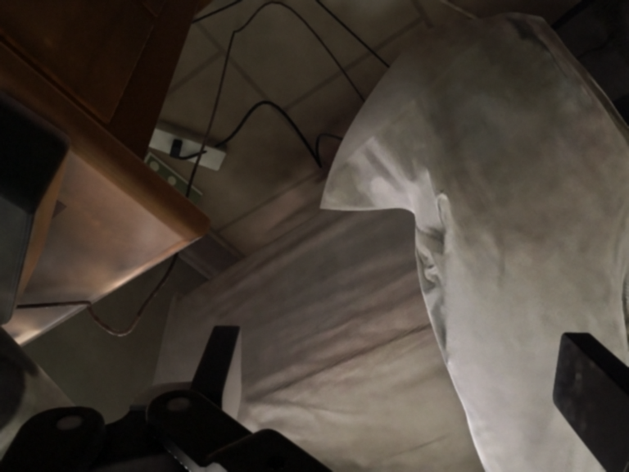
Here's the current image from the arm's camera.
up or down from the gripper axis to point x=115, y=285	Down
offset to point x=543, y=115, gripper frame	Right 13.4 cm; up 5.2 cm; forward 24.3 cm
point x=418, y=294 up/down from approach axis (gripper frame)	Down 13.5 cm
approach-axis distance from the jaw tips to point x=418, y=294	40.1 cm
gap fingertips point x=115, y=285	35.1 cm
